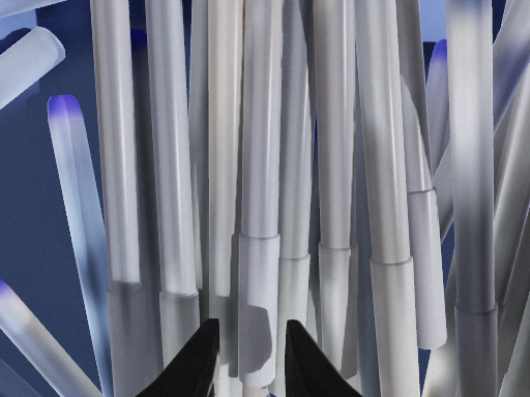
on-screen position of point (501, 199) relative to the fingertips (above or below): above
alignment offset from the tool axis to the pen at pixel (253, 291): 0.000 m to the right; 0.010 m up
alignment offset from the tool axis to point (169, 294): 0.021 m to the left; 0.008 m up
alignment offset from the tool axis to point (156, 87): 0.022 m to the left; 0.058 m up
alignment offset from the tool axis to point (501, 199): 0.072 m to the right; 0.024 m up
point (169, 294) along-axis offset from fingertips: 0.007 m
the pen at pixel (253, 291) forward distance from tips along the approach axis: 0.006 m
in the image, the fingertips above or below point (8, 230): below
